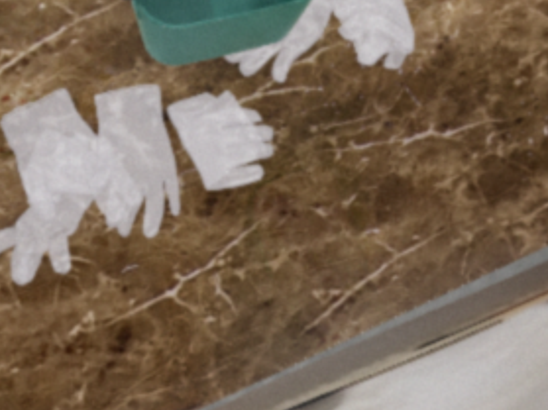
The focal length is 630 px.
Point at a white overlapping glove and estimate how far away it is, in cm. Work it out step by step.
Position in the image: (54, 150)
Endpoints: (19, 174), (95, 147)
Span in pixels = sqrt((95 - 19)**2 + (174 - 147)**2) = 81 px
True span ~ 11.5 cm
Depth = focal length * true span / span in pixels = 630 * 11.5 / 81 = 89.4 cm
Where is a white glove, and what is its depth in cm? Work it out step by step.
Position in the image: (144, 148)
Endpoints: (117, 90), (137, 210)
Span in pixels = sqrt((137 - 117)**2 + (210 - 90)**2) = 122 px
True span ~ 17.9 cm
Depth = focal length * true span / span in pixels = 630 * 17.9 / 122 = 92.4 cm
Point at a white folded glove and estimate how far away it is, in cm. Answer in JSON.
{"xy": [368, 20], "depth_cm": 99.7}
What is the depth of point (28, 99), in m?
0.924
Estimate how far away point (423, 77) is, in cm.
101.4
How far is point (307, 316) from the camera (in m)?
0.961
